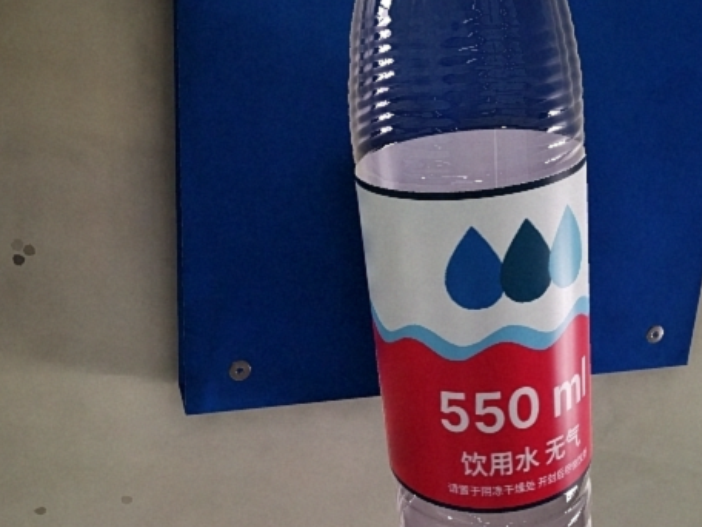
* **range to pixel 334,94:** 25.3 centimetres
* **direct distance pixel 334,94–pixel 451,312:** 7.6 centimetres
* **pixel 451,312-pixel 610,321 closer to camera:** pixel 451,312
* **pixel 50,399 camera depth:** 28.0 centimetres
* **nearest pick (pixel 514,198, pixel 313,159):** pixel 514,198
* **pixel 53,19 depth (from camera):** 23.8 centimetres
